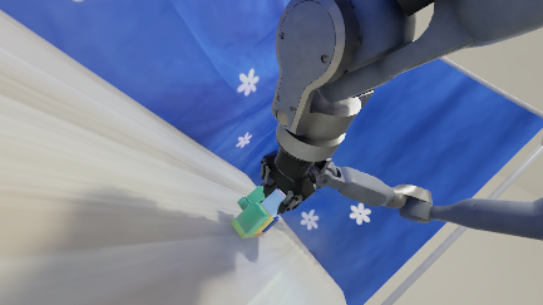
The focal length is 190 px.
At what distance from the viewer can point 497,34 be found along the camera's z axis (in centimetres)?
9.6

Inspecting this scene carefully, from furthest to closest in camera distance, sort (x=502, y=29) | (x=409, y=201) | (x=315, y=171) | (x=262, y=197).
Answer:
(x=409, y=201), (x=315, y=171), (x=262, y=197), (x=502, y=29)

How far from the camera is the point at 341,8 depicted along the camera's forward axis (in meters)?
0.109

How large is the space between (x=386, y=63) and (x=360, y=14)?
3.6 centimetres

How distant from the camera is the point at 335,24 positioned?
0.110m

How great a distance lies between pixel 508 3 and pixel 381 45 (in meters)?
0.050

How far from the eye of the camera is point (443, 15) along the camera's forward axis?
0.354 ft

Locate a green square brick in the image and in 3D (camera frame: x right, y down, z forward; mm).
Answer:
[247, 224], at (-37, 117, 310)

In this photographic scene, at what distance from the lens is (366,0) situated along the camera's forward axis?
118 millimetres

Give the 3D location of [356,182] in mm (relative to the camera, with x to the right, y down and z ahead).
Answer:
(277, 99, 634)

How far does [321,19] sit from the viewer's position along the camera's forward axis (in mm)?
114

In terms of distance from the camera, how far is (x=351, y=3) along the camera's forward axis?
118mm

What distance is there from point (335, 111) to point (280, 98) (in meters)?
0.053

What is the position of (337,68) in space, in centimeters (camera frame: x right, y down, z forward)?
(4.2, -5.2, 12.2)

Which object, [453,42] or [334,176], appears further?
[334,176]

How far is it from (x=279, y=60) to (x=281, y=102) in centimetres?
3.2

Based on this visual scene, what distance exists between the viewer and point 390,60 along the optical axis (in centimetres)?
13.1

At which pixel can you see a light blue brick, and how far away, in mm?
(274, 201), 360 mm

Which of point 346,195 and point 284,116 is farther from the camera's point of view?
point 346,195
